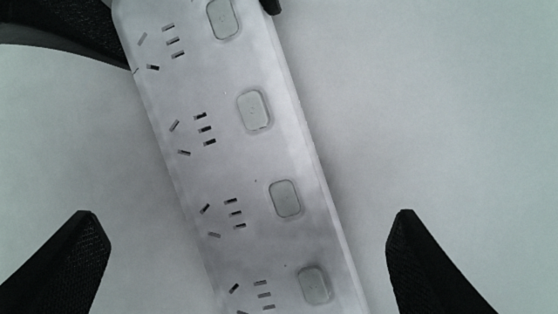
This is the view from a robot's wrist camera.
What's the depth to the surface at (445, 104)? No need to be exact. 0.17 meters
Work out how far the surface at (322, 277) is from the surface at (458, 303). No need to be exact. 0.08 meters
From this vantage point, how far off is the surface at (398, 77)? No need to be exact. 0.17 meters
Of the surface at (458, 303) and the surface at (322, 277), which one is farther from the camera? the surface at (322, 277)
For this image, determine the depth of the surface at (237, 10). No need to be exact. 0.15 meters
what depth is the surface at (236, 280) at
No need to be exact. 0.17 meters
